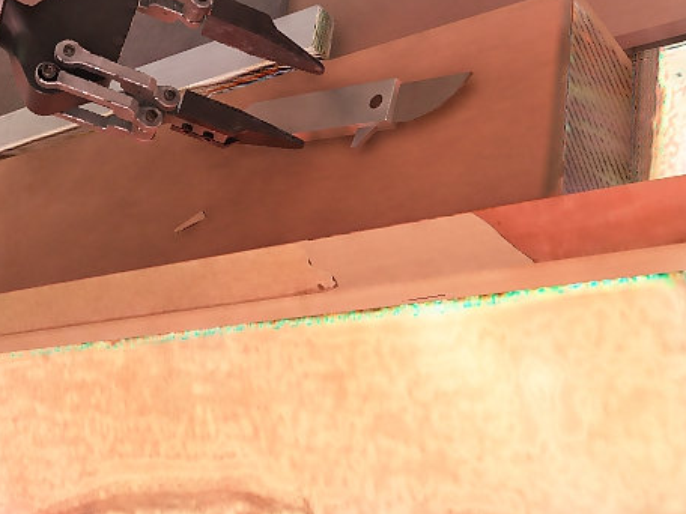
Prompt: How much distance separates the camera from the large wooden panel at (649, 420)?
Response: 143 mm

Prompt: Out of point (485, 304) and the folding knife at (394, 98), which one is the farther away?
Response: the folding knife at (394, 98)

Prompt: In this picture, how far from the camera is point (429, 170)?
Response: 452 mm

